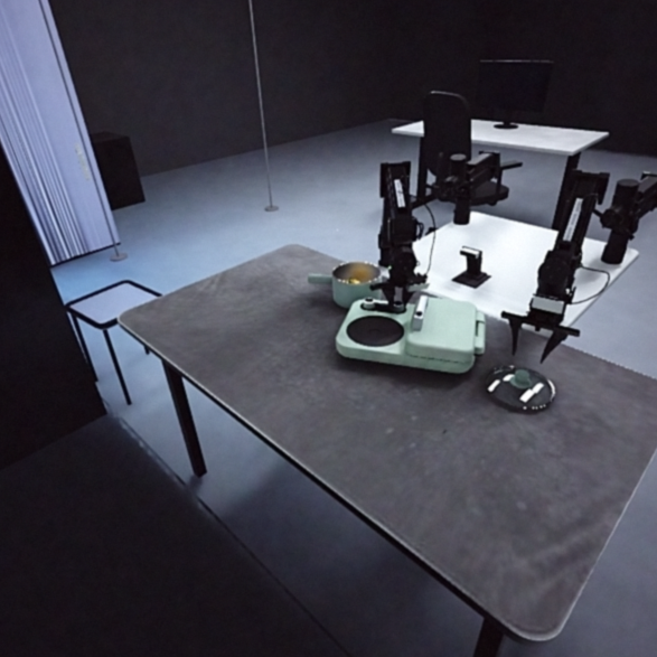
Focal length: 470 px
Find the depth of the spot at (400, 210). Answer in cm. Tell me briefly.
Maybe 122 centimetres.
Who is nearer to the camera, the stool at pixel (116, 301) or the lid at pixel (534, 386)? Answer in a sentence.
The lid is in front.
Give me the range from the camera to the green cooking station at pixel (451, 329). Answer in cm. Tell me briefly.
120 centimetres, roughly.
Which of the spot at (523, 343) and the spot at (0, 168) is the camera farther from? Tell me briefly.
the spot at (0, 168)
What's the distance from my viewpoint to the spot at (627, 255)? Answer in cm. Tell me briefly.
About 167 centimetres.
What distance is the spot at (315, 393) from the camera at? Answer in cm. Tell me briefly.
About 115 centimetres from the camera.
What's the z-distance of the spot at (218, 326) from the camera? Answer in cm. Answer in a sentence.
I'd say 142 centimetres.
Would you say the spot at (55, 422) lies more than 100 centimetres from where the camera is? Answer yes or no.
yes
